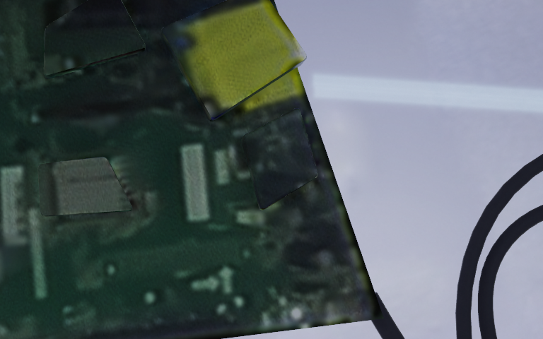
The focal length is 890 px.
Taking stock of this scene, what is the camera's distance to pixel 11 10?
0.351 meters

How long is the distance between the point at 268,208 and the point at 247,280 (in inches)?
1.17

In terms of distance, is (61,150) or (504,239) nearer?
(61,150)

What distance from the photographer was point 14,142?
0.344m

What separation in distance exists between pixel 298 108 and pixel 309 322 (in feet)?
0.283

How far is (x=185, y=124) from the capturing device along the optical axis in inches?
13.95

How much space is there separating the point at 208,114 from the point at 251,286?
0.230 ft

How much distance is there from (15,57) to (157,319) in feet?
0.383

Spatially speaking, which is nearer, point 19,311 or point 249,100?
point 19,311

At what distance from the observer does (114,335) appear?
0.341m

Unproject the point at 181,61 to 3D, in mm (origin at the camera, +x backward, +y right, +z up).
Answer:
(-349, -35, 43)

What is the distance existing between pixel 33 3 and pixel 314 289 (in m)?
0.159

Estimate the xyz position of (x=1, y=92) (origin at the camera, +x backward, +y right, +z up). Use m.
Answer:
(-0.346, -0.105, 0.030)

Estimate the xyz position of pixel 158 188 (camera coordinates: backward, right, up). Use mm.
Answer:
(-350, -44, -8)

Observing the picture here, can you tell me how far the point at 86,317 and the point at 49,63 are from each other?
9.9 cm

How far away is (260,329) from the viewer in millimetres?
350

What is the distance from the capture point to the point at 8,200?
341 millimetres

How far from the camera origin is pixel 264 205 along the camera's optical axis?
0.350 meters

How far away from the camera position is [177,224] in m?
0.350

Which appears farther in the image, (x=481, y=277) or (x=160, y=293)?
(x=481, y=277)

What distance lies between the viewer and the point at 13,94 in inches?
13.65
